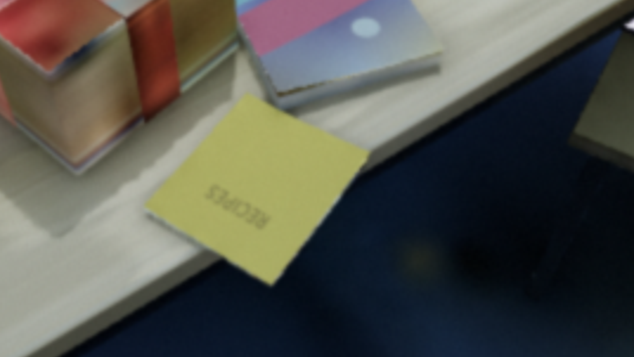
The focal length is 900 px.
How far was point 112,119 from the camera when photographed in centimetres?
69.7

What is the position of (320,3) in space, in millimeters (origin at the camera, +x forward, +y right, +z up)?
(802, 3, 157)

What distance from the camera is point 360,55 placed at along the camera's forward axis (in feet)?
2.512

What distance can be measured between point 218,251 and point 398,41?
9.89 inches

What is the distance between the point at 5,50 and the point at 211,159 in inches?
7.12

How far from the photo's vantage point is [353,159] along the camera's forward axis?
0.712 meters

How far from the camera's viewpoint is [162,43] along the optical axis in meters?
0.692

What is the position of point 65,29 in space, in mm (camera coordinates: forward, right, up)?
(632, -182, 108)

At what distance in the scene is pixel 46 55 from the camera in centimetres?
61.6

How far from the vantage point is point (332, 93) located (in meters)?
0.762

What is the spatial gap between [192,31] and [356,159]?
6.59 inches

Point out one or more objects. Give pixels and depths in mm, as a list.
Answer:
- striped book [315,34]: 778 mm
- yellow booklet [270,176]: 705 mm

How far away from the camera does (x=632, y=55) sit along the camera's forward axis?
121.1cm

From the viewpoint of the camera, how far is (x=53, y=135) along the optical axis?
0.681m
